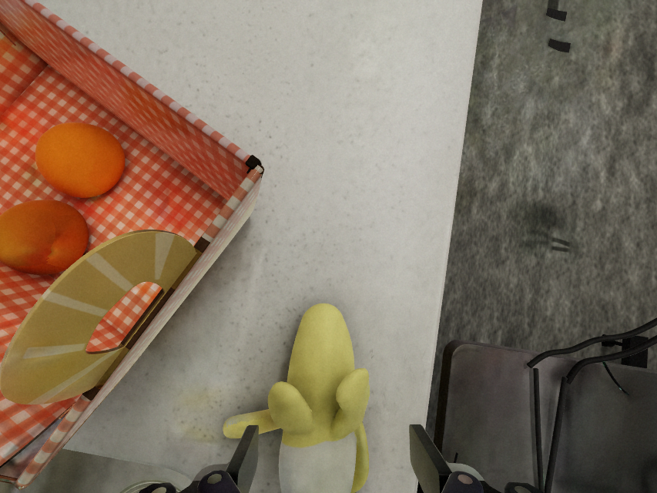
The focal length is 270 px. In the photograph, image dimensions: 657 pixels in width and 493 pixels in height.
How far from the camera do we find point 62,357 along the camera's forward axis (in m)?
0.095

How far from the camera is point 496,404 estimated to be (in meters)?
0.277

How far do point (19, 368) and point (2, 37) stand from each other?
26.0 cm

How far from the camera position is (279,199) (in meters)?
0.224

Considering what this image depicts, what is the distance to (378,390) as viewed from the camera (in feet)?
0.699

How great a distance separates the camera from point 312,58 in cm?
23.8

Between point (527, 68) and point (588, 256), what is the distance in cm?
86.7

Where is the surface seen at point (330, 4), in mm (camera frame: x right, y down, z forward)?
(1, -222, 244)

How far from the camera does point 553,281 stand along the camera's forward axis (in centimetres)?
113.3

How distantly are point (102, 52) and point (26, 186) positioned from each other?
6.20 inches

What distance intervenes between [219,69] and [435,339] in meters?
0.296

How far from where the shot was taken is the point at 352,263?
22.2 centimetres

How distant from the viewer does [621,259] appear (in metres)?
1.157

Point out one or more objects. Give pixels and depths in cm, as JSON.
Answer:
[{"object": "orange", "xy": [91, 167], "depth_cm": 18.7}]

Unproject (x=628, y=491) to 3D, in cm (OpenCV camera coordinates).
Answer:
(29.7, 24.4, 27.5)

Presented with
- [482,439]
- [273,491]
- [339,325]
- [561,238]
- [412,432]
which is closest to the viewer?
[412,432]

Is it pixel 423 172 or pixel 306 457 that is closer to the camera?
pixel 306 457

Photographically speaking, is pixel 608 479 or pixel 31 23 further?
pixel 608 479
